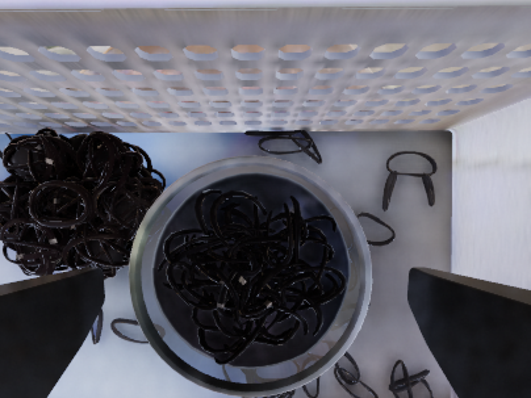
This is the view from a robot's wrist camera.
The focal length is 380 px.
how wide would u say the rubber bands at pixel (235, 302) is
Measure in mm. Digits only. 68
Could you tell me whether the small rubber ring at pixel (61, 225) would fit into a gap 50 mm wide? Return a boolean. True
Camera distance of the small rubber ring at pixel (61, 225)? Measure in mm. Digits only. 148
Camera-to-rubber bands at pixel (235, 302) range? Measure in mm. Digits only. 126
